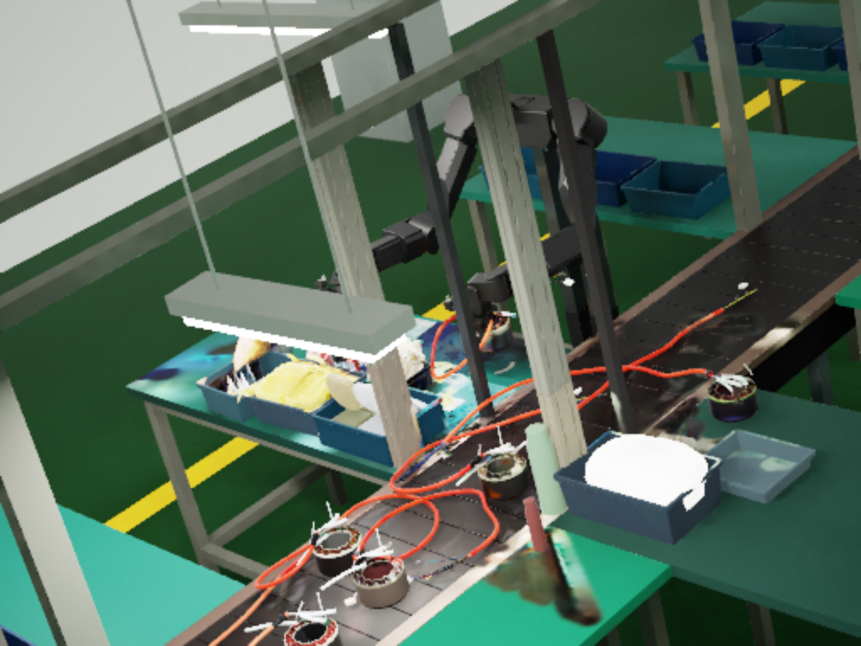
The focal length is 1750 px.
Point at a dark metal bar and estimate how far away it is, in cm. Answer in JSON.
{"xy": [473, 359], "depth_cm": 446.3}
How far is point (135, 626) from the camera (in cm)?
404.2
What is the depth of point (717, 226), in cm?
528.4
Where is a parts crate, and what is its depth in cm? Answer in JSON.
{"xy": [651, 187], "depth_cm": 559.1}
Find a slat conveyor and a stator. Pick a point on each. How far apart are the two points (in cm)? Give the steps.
Slat conveyor: pixel (819, 226), depth ≈ 511.9 cm
Stator: pixel (498, 332), depth ≈ 474.5 cm
Difference across the image ≈ 100.5 cm
Depth difference = 511.9 - 474.5 = 37.4 cm
Straight-line distance = √(difference across the image² + depth difference²) = √(100.5² + 37.4²) = 107.2 cm
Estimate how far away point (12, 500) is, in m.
3.014
